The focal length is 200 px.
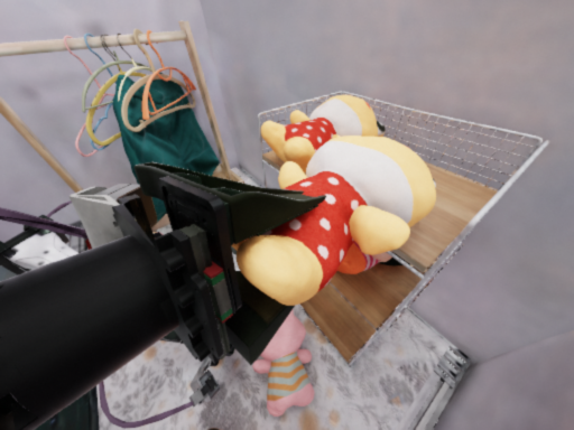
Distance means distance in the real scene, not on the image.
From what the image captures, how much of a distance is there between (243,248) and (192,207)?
0.031 meters

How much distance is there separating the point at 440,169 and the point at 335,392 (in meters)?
0.491

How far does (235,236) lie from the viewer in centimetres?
8.6

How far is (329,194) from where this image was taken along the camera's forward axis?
0.140 meters

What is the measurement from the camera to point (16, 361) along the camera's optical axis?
6.5 centimetres

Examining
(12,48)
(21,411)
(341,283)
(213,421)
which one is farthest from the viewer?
(12,48)

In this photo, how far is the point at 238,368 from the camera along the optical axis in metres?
0.481

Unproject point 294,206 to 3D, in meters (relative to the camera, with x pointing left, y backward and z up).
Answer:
(-0.004, -0.113, 0.005)

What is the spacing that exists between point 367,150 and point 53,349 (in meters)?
0.193

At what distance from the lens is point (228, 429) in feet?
1.347

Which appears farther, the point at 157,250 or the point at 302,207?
the point at 302,207

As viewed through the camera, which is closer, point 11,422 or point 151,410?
point 11,422

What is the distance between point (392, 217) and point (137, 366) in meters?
0.672

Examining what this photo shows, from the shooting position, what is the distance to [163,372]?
0.483 metres

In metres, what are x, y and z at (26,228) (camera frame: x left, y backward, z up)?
(0.503, -0.393, -0.027)

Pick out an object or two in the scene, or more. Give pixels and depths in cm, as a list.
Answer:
- beige clothes hanger [129, 92]: 55.4 cm
- orange clothes hanger [147, 93]: 58.9 cm
- yellow clothes hanger [94, 140]: 55.7 cm
- wooden clothes rack [187, 36]: 65.1 cm
- yellow stuffed toy [289, 260]: 9.7 cm

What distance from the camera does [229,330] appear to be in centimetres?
13.2

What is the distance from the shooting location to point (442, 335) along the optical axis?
1.723ft
